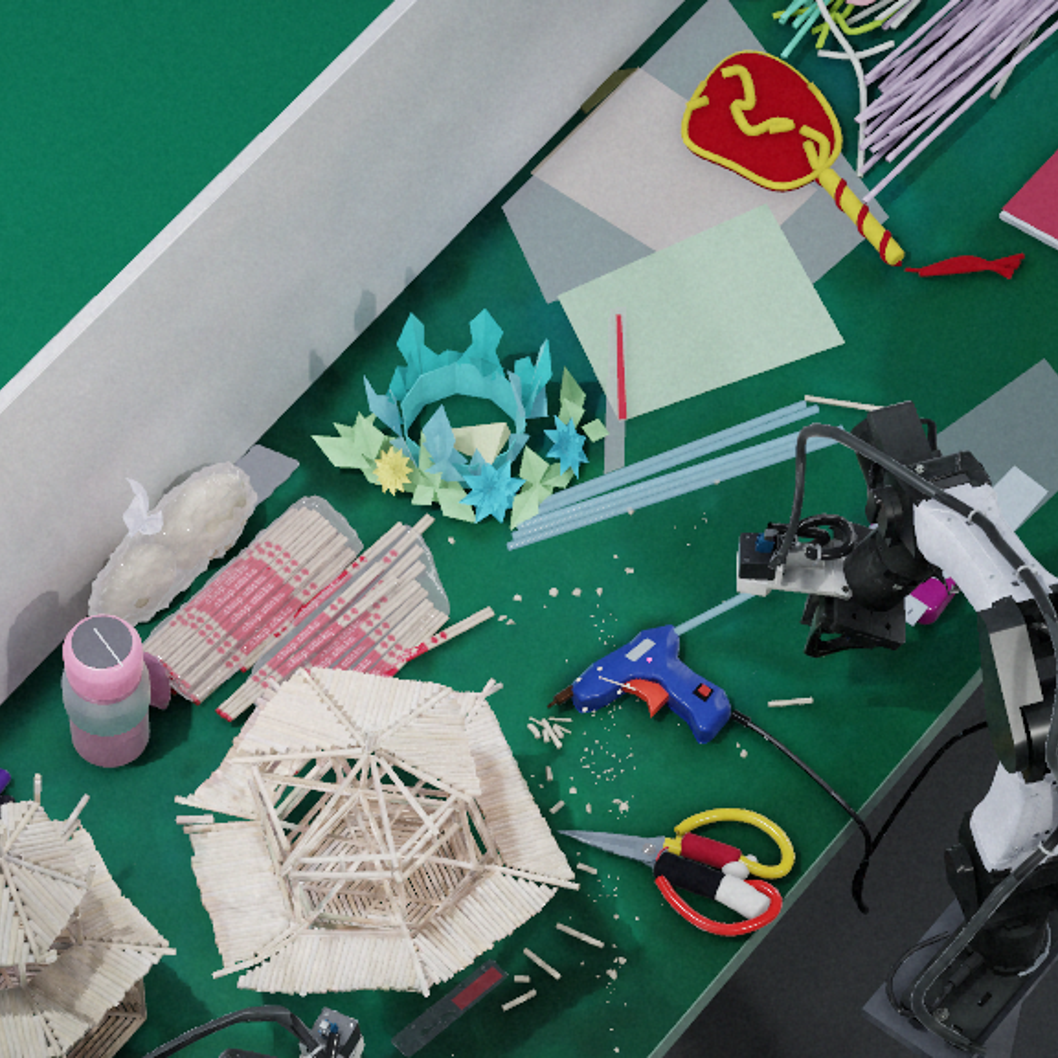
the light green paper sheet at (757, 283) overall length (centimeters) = 21
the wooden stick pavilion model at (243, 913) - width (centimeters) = 27
